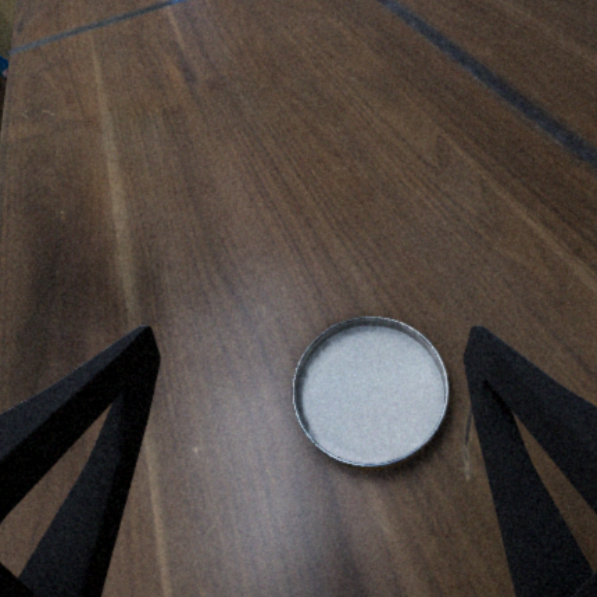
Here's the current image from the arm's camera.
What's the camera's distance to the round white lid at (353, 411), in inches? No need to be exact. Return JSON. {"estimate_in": 9}
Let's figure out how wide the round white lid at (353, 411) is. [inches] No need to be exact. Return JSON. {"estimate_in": 3}
